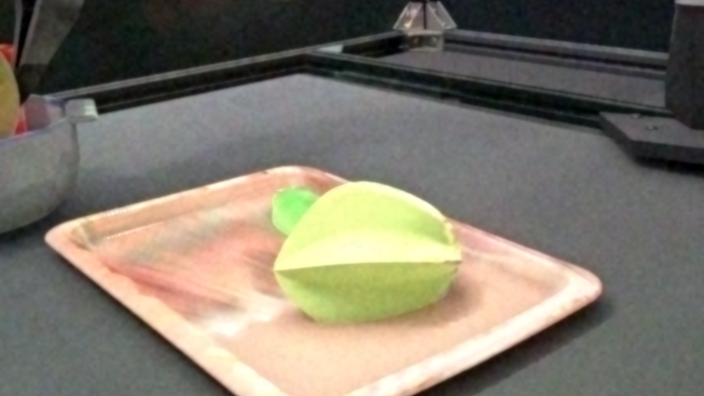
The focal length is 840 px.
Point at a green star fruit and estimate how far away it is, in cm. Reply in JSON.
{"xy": [352, 271], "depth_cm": 30.8}
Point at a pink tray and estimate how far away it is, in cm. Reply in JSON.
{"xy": [181, 291], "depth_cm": 34.9}
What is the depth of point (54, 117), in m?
0.476
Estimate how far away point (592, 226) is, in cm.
40.8
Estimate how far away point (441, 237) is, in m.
0.332
